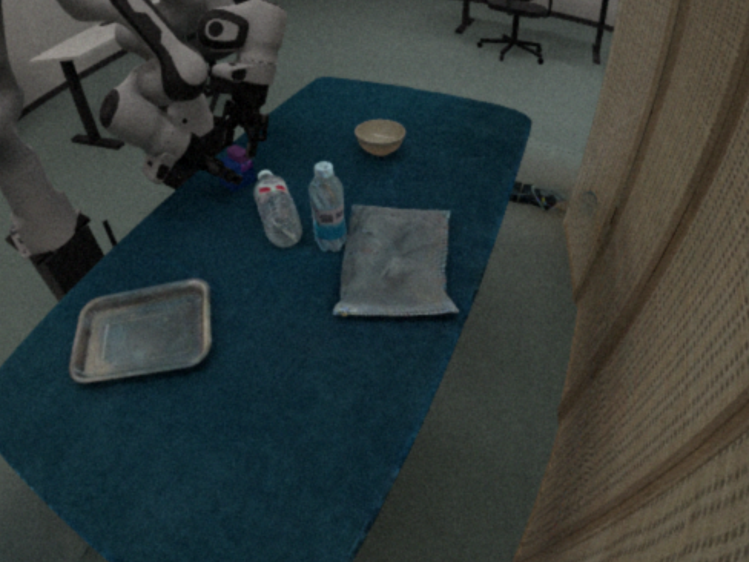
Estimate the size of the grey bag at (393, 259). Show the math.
True size ≈ 17.9 cm
Edge pixels: (344, 260), (446, 258)
Size in the image = √((446 − 344)² + (260 − 258)²) = 102 px
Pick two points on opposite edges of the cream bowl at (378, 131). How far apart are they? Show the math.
True size ≈ 11.2 cm
Edge pixels: (356, 137), (403, 137)
Size in the image = 403 − 356 = 47 px
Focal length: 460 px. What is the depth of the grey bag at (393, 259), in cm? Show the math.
Depth = focal length × true size ÷ size in the image = 460 × 17.9 ÷ 102 = 80.7 cm
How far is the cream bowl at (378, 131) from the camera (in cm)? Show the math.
Depth = focal length × true size ÷ size in the image = 460 × 11.2 ÷ 47 = 109.6 cm
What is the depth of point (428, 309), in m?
0.694
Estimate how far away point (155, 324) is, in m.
0.745
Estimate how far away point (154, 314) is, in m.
0.762
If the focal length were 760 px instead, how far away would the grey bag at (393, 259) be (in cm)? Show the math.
Depth = focal length × true size ÷ size in the image = 760 × 17.9 ÷ 102 = 133.4 cm
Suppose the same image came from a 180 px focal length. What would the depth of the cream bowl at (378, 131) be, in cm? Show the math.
Depth = focal length × true size ÷ size in the image = 180 × 11.2 ÷ 47 = 42.9 cm
